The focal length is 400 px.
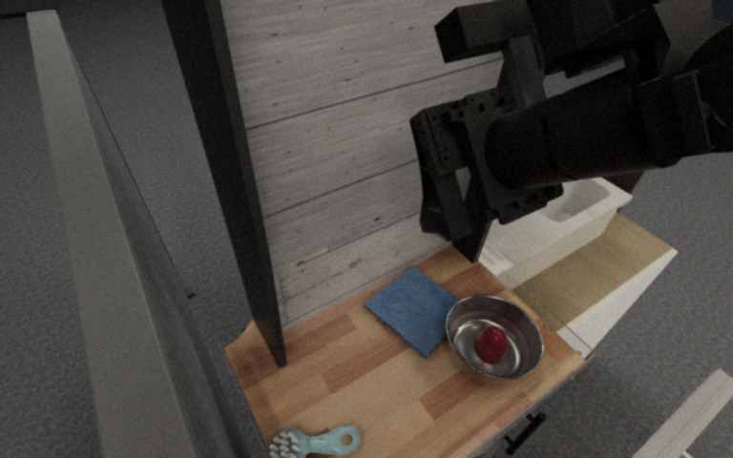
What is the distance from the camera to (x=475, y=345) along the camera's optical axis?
20.51 inches

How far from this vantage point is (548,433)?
102.7 cm

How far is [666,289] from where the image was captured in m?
1.375

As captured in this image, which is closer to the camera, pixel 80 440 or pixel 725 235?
pixel 80 440

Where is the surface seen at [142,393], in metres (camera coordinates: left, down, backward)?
(0.133, 0.098, -0.238)

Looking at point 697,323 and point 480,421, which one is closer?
point 480,421

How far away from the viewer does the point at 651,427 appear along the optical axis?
1047 millimetres

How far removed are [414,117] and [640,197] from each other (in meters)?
1.832

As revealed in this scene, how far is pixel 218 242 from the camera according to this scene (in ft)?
4.752

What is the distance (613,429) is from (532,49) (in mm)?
1133

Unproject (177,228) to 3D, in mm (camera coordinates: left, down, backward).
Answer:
(705, -2, -1491)

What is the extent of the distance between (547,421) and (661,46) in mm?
1101

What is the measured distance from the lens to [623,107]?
198 mm

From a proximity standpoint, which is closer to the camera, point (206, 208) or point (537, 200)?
point (537, 200)

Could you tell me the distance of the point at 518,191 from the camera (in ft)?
0.997

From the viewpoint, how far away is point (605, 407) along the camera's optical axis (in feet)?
3.541

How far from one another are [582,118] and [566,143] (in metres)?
0.016
